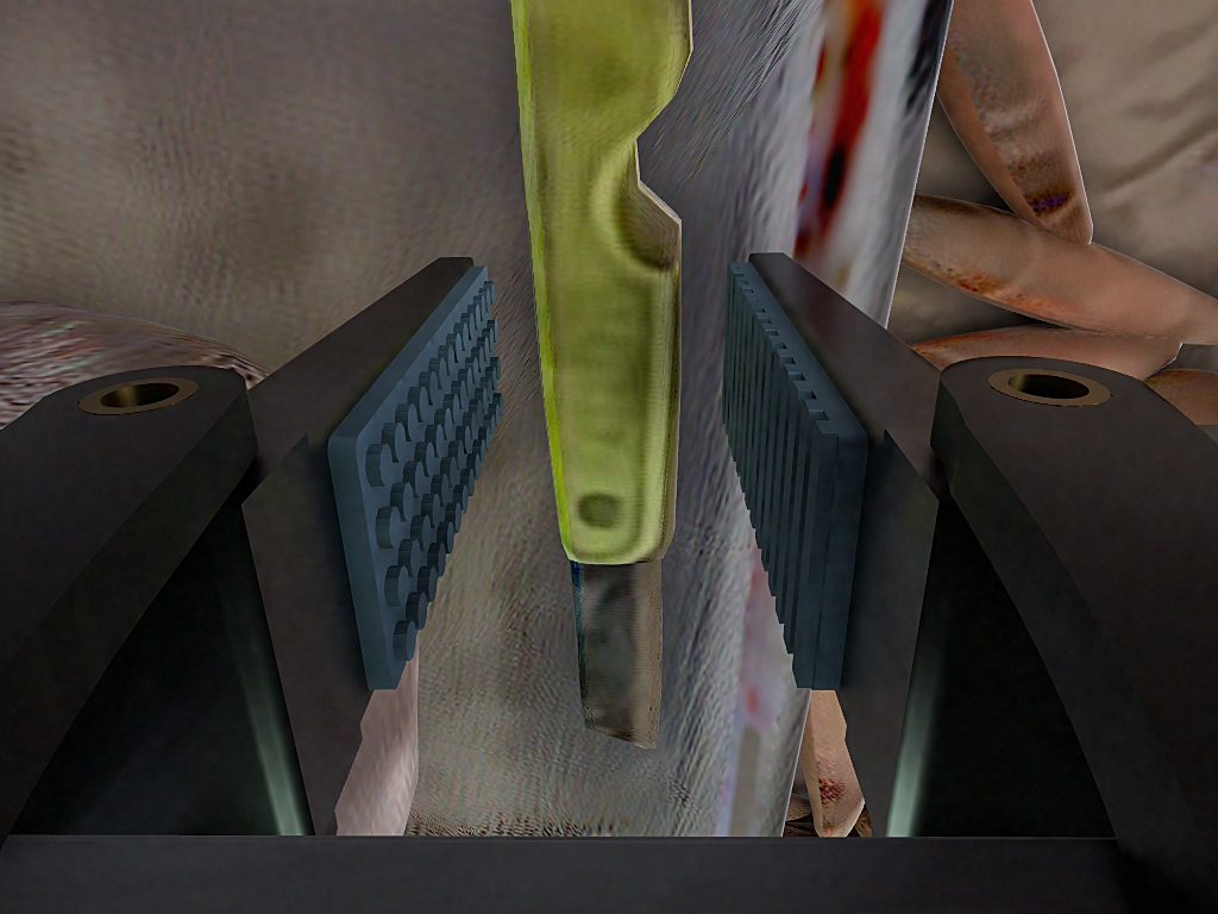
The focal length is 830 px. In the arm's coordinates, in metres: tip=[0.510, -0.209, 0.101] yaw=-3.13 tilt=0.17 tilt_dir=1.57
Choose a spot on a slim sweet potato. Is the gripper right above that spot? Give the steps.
Slim sweet potato: pixel (1062, 295)
Where the gripper would land: (612, 330)
Gap right in the image: about 0.113 m
Gap up in the image: about -0.037 m (measured in the arm's xy plane; from this camera angle, the point appears above the landing spot)
Image right, in the arm's axes = (cos(yaw), sin(yaw)) = (cos(-3.13), sin(-3.13)) = (-1.000, -0.012)
Image up, in the arm's axes = (-sin(yaw), cos(yaw)) = (0.012, -1.000)
Move = gap right * image right + gap up * image up = 0.113 * (-1.000, -0.012) + (-0.037) * (0.012, -1.000) = (-0.113, 0.036) m
New position = tip + move = (0.510, -0.209) + (-0.113, 0.036) = (0.397, -0.173) m
Distance to move = sqrt((-0.113)^2 + 0.036^2) = 0.119 m
Lined up (within 0.02 m)? 0.119 >= 0.02, so no
